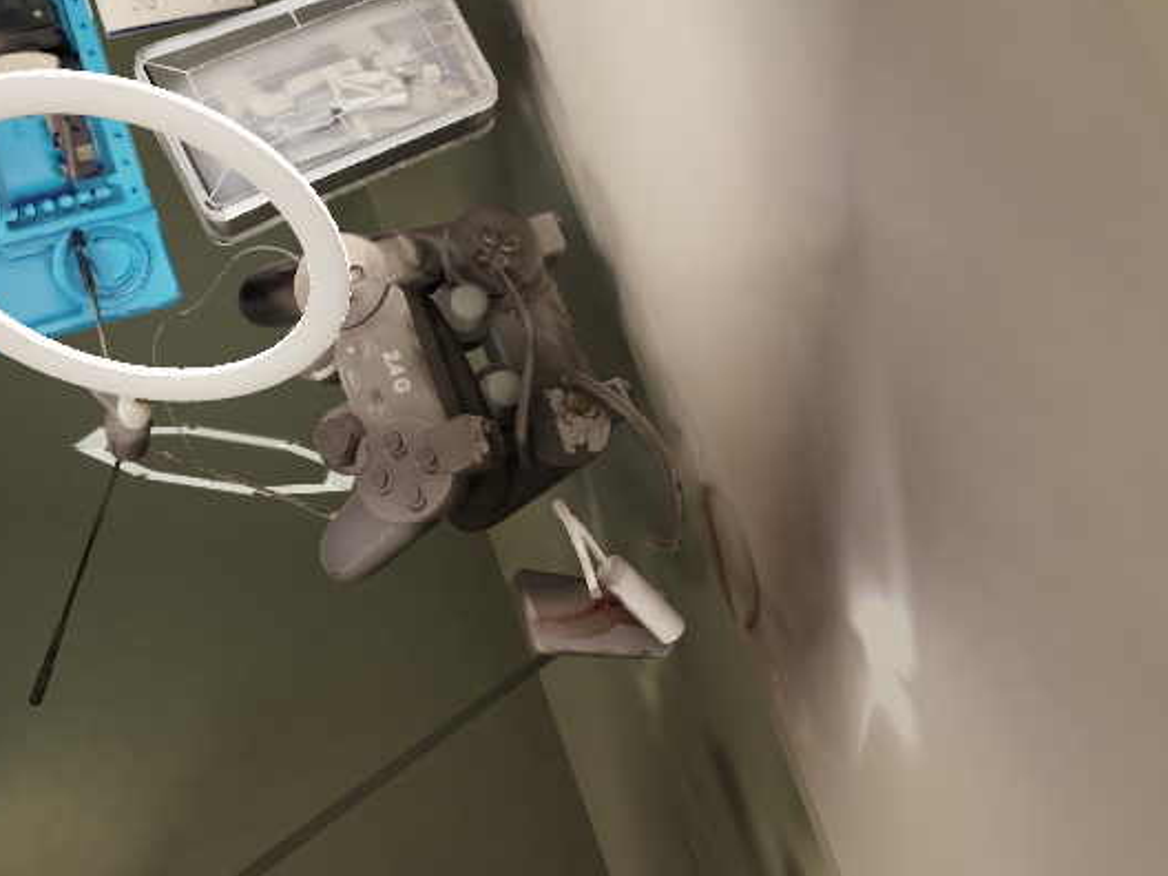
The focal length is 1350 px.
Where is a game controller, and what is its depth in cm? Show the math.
Pixel: (410, 489)
Opposite edges: (376, 241), (418, 539)
Apparent size = √((418 − 376)² + (539 − 241)²) = 301 px
Physical size ≈ 13.4 cm
Distance = focal length × physical size / apparent size = 1350 × 13.4 / 301 = 60.1 cm
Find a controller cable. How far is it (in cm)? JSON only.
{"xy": [571, 379], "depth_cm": 62.9}
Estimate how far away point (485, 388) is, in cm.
63.7
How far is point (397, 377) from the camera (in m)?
0.596
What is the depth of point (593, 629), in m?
0.623
